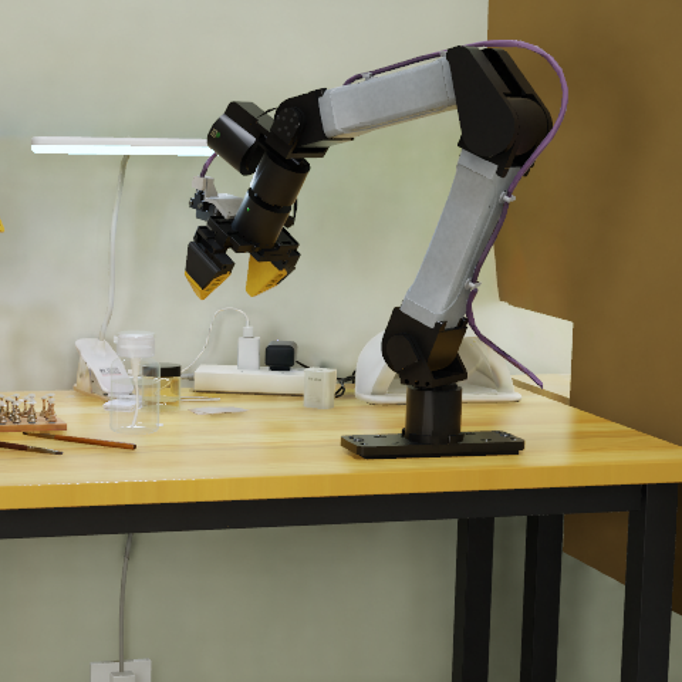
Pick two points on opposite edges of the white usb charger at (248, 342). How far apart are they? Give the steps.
Actual size: about 6.5 cm
Opposite edges: (248, 321), (248, 369)
Apparent size = 369 - 321 = 48 px
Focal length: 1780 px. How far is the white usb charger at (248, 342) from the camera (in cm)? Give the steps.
Distance = focal length * actual size / apparent size = 1780 * 6.5 / 48 = 241.0 cm
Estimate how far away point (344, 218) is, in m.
2.489
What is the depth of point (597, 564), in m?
2.282
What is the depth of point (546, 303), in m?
2.416
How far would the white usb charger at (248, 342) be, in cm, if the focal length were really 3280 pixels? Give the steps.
Distance = focal length * actual size / apparent size = 3280 * 6.5 / 48 = 444.2 cm
